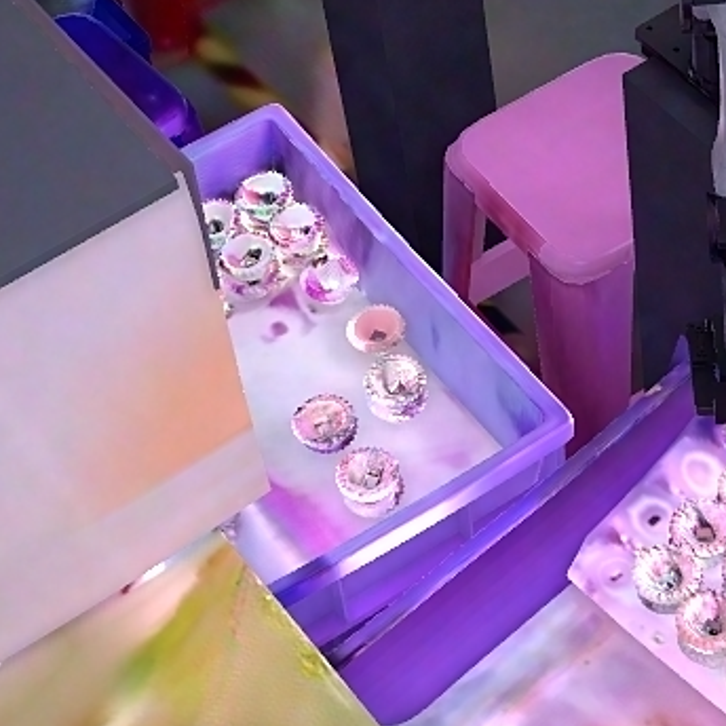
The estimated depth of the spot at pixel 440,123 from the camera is 279 cm.
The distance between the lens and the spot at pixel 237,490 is 186 cm.
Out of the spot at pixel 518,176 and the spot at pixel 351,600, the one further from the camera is the spot at pixel 518,176.
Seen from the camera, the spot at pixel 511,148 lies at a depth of 256 cm.
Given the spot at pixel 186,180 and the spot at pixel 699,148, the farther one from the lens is the spot at pixel 699,148.
